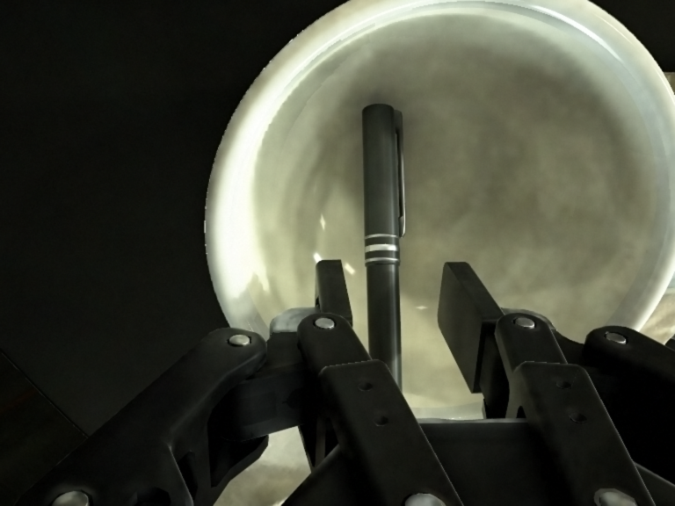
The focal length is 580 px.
Measured in 3D, the distance from point 489,198 to point 197,312 is 0.122 metres.
From the viewpoint of this photo, point 562,486 is 0.081 metres away.
The image puts point 193,328 at a depth of 0.234 metres.
The camera depth at point 197,312 is 0.231 metres.
Straight-line distance, point 562,486 to point 176,321: 0.179 metres.
Comparing how far point 668,276 and point 489,198 are from the camera, the farther is point 489,198.
The image puts point 176,321 at a depth of 0.232 metres.
Along the camera's viewing axis, point 259,167 is 0.173 metres out.
